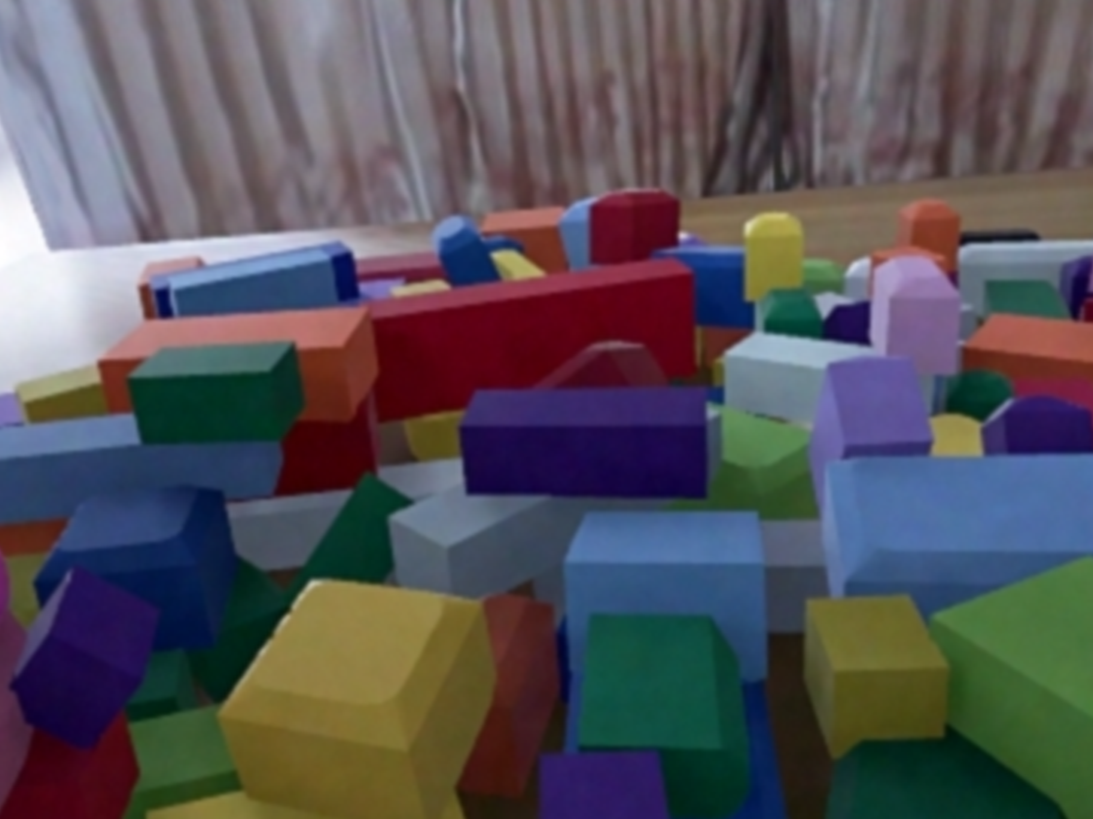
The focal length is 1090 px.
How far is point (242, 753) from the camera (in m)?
0.09
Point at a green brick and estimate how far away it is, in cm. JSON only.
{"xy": [656, 686], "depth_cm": 8.0}
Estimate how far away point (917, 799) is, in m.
0.07
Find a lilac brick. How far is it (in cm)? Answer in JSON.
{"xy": [866, 388], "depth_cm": 10.5}
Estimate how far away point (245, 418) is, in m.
0.12
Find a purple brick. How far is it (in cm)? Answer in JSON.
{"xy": [83, 683], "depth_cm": 8.2}
